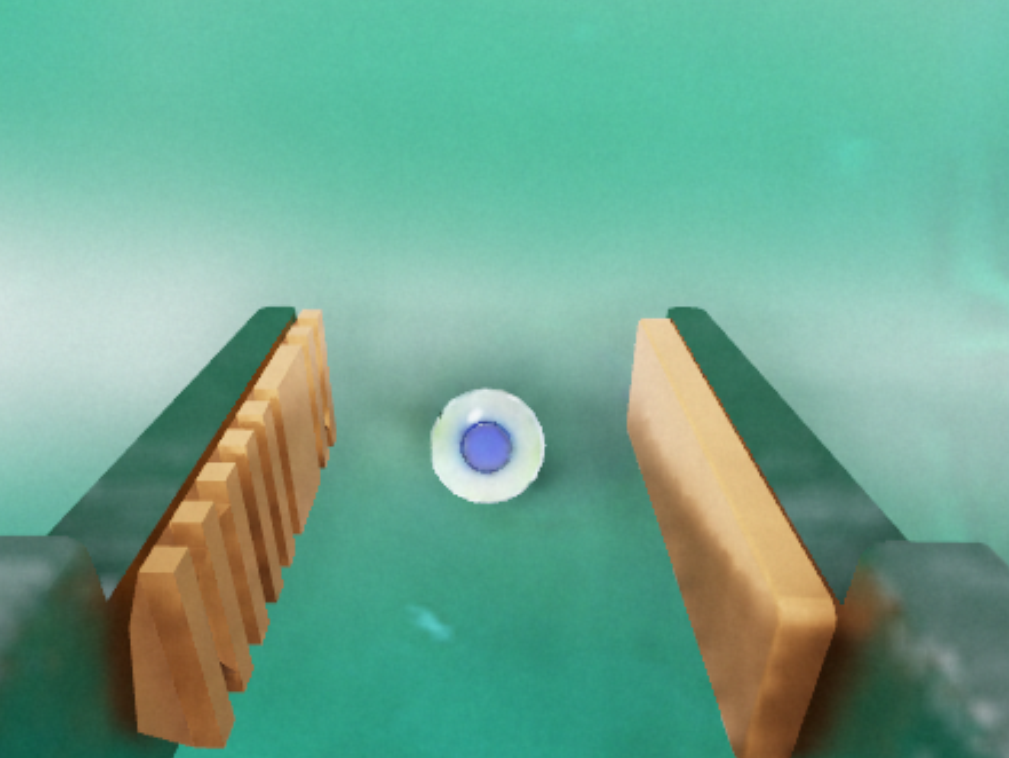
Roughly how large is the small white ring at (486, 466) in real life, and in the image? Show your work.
Actual span ≈ 1.5 cm
Edges: (487, 389), (487, 503)
Apparent span = 503 − 389 = 114 px
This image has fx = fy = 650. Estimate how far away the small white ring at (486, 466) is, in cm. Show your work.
Distance from the camera = focal length × actual span ÷ apparent span = 650 × 1.5 ÷ 114 = 8.6 cm
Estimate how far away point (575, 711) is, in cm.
8.7
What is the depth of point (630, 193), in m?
0.084
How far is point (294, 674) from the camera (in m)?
0.088
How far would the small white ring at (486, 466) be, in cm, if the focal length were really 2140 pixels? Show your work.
Distance from the camera = focal length × actual span ÷ apparent span = 2140 × 1.5 ÷ 114 = 28.2 cm
